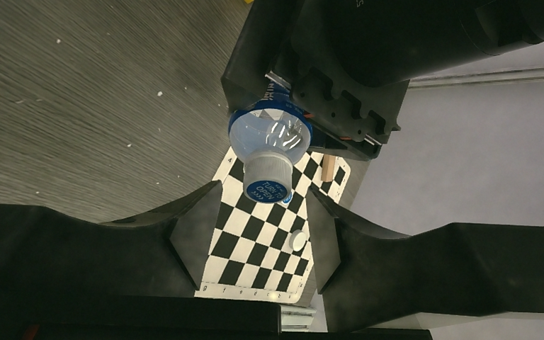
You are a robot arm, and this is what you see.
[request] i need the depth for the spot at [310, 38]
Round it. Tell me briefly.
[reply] Maybe 4 inches.
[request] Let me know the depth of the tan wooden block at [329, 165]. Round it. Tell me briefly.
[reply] Roughly 18 inches from the viewpoint.
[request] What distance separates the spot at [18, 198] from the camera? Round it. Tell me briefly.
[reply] 7 inches or so.
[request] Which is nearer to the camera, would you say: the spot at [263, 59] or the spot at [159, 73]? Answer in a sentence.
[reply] The spot at [263, 59] sits closer.
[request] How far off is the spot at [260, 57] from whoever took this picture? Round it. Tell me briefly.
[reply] Roughly 4 inches from the viewpoint.
